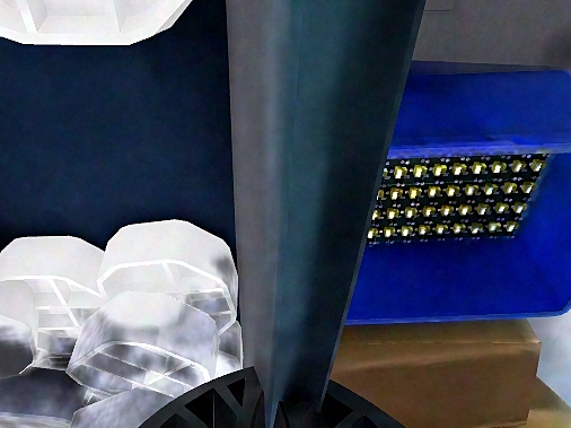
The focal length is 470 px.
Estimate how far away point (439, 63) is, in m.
0.88
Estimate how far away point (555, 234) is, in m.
0.95
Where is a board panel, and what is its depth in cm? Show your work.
Position in the image: (450, 210)
Edges: (416, 212), (525, 207)
Size in pixels = √((525 − 416)² + (212 − 207)²) = 109 px
Physical size ≈ 22.7 cm
Distance = focal length × physical size / size in pixels = 470 × 22.7 / 109 = 97.9 cm
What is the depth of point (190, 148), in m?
0.12
